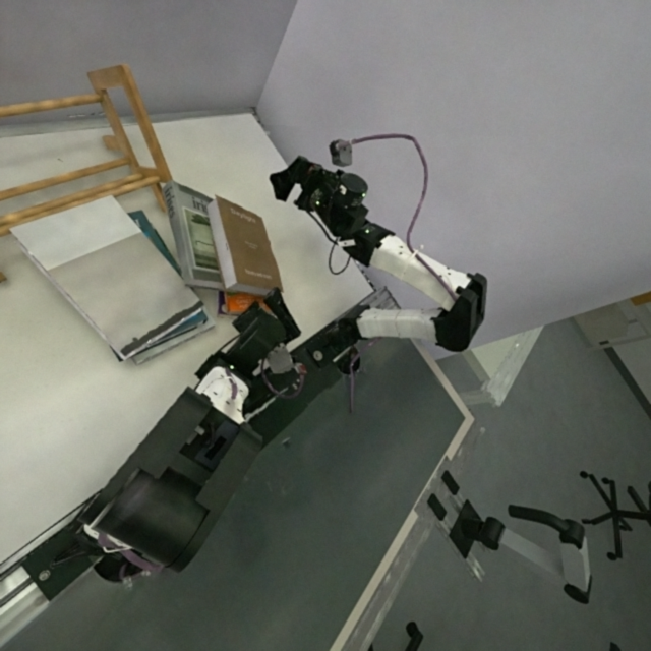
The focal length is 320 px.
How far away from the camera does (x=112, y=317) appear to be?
0.551m

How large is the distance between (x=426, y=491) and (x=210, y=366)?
74.2 cm

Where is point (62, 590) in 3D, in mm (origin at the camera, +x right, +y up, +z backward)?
(-394, -397, -479)

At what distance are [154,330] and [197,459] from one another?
0.348 metres

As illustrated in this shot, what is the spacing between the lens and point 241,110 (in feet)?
3.407

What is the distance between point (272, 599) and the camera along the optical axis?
0.623 meters

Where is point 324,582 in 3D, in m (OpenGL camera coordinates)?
(-0.001, -0.548, -0.682)

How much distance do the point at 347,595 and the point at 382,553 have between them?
4.84 inches

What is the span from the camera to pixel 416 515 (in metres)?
0.854

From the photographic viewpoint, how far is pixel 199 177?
0.860 metres

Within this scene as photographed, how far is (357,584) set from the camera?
2.347 ft

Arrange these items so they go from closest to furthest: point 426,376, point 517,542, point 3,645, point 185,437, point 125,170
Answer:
point 185,437
point 3,645
point 125,170
point 517,542
point 426,376

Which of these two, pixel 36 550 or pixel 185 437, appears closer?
pixel 185 437

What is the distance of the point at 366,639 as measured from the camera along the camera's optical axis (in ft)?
2.285

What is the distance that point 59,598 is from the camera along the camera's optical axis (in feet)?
1.590

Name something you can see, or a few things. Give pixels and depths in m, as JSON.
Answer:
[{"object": "brown book", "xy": [242, 244], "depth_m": 0.702}, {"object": "wooden rack", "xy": [144, 172], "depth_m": 0.719}, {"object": "grey book", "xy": [183, 208], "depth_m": 0.649}, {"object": "white book", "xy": [211, 324], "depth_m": 0.707}]

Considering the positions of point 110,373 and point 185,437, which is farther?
point 110,373

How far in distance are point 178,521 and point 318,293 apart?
0.731m
